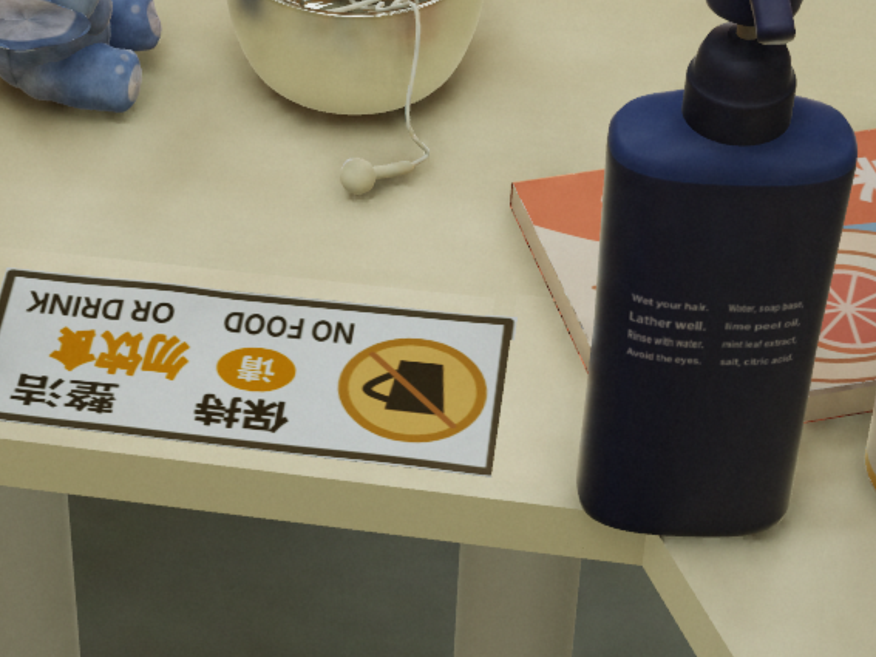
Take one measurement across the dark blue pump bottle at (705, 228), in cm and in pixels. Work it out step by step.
Physical size: about 7.8 cm
Endpoints: (601, 219), (840, 241)
Apparent size = sqrt((840 - 601)^2 + (241 - 219)^2) = 240 px
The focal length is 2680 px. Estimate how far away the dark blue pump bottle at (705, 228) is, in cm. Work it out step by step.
Depth = focal length * physical size / apparent size = 2680 * 7.8 / 240 = 87.1 cm
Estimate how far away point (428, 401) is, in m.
1.012
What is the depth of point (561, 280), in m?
1.041
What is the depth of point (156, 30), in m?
1.158
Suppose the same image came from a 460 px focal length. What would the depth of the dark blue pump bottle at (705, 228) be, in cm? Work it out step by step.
Depth = focal length * physical size / apparent size = 460 * 7.8 / 240 = 14.9 cm
